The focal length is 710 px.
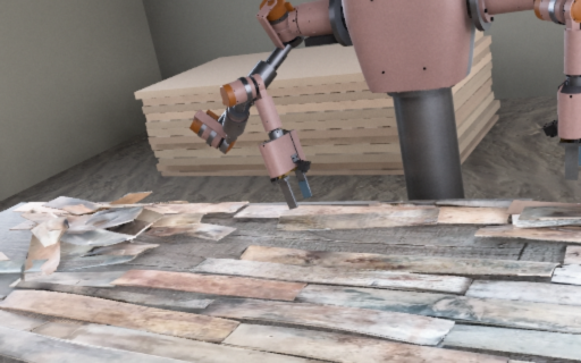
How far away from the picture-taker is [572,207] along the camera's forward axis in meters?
1.564

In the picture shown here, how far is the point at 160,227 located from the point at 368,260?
715 mm

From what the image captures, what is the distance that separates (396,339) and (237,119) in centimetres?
74.8

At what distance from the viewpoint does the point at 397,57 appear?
1.782 metres

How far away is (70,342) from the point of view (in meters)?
1.441

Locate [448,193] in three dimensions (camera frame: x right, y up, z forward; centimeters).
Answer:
(42.5, -3.2, 191.2)

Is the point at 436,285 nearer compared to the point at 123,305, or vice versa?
the point at 436,285

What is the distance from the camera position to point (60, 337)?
4.911 ft

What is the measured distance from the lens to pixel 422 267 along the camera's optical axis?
1.477 metres

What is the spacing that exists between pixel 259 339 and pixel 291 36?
0.985 metres

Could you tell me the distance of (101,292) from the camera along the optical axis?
1669 millimetres

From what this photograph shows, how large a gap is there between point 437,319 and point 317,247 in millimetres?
482

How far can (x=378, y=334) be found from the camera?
1267 millimetres

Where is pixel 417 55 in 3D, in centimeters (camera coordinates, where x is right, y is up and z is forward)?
(31.2, 31.2, 175.6)

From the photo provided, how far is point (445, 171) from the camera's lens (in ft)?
6.207

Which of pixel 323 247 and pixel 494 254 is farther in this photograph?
pixel 323 247

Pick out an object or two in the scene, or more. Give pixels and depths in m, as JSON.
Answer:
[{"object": "weathered wooden plank", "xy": [417, 331], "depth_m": 1.256}, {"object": "stained plank", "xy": [386, 264], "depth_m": 1.522}, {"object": "long pale plank", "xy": [347, 278], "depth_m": 1.488}, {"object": "reddish brown plank", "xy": [227, 285], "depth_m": 1.569}]

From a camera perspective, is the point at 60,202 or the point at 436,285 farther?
the point at 60,202
